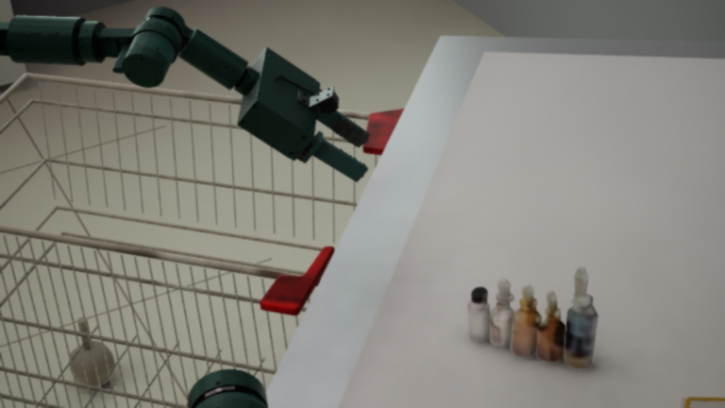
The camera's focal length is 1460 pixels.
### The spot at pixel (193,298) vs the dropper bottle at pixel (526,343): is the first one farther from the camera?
Yes

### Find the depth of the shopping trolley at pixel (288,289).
2.01 meters

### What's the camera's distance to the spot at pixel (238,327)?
3.22 meters

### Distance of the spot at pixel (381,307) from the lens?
1.92 meters

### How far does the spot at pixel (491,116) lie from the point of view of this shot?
2.35 meters

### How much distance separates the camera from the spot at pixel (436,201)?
2.14 meters

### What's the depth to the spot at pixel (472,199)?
2.13 meters

